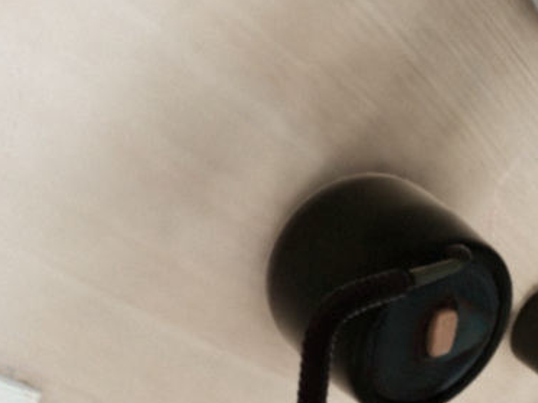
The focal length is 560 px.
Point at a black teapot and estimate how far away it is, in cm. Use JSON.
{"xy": [360, 248], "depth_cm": 19.5}
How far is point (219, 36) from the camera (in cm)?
19.4
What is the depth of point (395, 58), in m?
0.229
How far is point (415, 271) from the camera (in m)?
0.171
